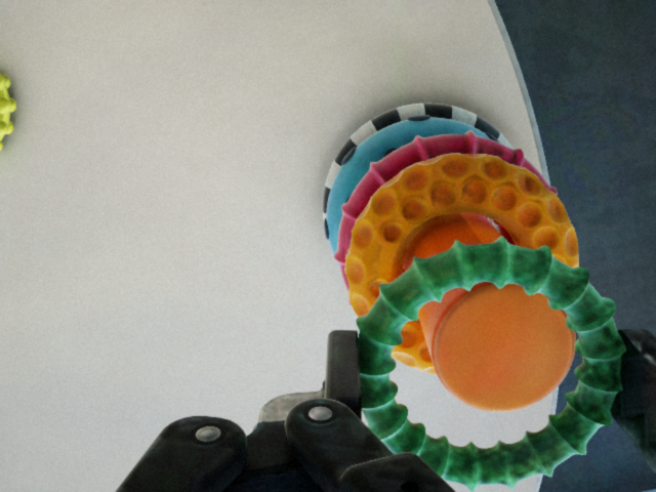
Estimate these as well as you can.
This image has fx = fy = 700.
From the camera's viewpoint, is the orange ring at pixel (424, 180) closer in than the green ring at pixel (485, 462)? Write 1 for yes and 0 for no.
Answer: 0
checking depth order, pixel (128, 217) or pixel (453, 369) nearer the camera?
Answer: Comparing pixel (128, 217) and pixel (453, 369), the smaller distance from the camera belongs to pixel (453, 369).
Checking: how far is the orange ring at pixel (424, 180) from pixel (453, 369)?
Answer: The vector from the orange ring at pixel (424, 180) to pixel (453, 369) has a length of 82 millimeters.
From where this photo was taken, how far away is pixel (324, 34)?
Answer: The estimated depth of pixel (324, 34) from the camera is 356 millimeters.
